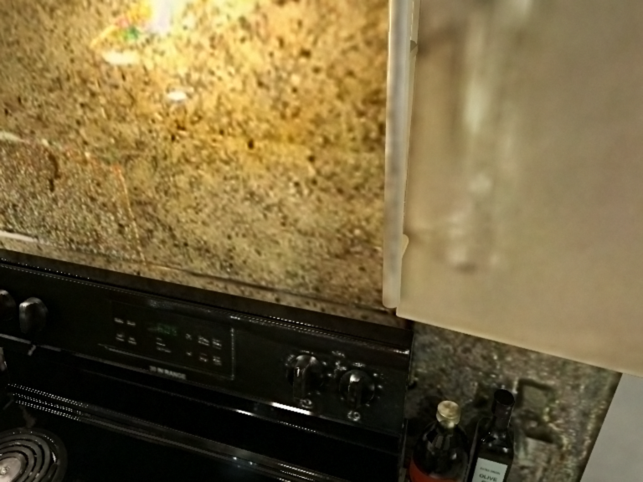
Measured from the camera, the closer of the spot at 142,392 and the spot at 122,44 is the spot at 122,44.
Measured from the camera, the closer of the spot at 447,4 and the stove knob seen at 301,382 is the spot at 447,4.
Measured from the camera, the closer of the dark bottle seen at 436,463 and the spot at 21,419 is the dark bottle seen at 436,463.
